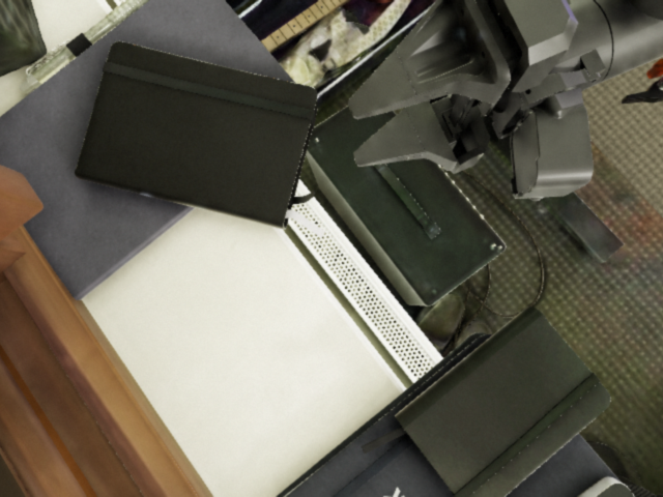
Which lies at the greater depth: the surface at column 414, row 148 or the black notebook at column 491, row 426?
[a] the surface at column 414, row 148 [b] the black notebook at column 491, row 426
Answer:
a
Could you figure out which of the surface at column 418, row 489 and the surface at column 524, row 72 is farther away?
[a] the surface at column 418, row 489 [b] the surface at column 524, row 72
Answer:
a
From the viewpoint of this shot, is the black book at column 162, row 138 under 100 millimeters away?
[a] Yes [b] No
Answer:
b
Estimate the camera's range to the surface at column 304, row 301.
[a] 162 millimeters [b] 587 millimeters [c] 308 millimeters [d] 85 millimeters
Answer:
c
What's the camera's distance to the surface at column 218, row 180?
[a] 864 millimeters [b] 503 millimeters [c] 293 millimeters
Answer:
c
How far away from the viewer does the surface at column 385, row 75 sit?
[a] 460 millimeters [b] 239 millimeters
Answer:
b
